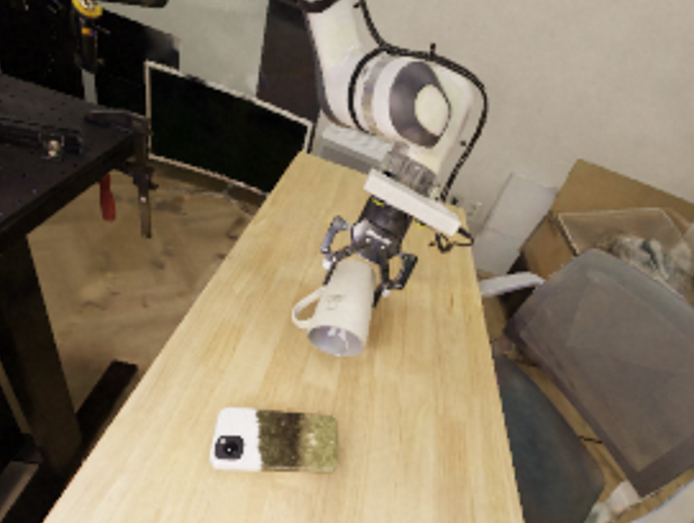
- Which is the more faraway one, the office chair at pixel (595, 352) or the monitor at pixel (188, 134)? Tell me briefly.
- The monitor is the farther one.
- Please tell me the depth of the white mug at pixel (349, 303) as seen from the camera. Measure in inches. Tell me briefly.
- Maybe 21.9 inches.
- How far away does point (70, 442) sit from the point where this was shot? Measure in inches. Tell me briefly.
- Depth: 36.9 inches.
